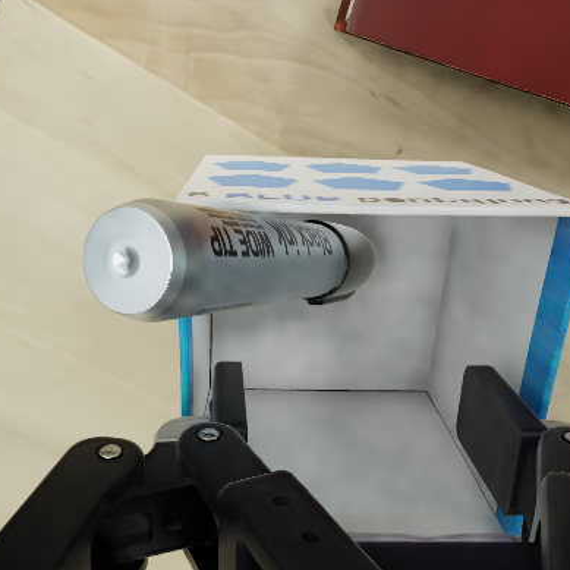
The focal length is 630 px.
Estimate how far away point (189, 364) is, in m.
0.149
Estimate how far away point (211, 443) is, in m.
0.119
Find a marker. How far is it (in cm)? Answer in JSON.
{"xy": [270, 254], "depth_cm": 12.9}
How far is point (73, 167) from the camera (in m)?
0.265
